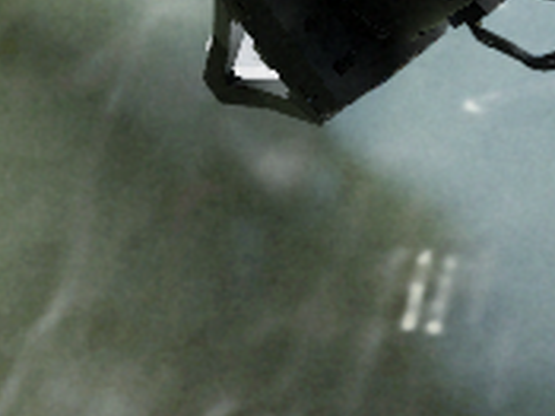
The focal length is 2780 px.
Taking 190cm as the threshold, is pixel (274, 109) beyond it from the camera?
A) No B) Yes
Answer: A
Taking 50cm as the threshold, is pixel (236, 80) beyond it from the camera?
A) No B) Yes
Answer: B
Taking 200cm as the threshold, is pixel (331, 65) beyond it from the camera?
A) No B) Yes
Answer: A
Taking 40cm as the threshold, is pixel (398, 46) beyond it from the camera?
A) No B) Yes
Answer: B
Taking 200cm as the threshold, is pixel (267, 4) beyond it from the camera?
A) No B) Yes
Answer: A
